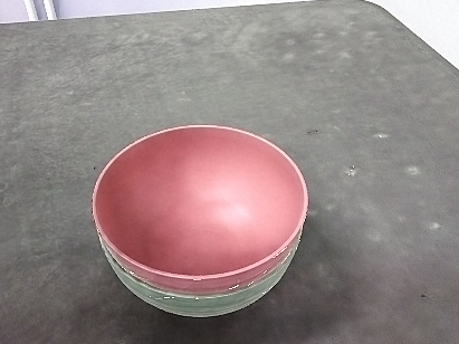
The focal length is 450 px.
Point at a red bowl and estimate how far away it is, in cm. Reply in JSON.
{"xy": [235, 198], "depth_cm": 38.4}
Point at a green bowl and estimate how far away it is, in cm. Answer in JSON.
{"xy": [139, 287], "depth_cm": 28.7}
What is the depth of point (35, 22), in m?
0.64
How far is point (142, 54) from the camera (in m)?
0.60
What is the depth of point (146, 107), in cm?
52.7
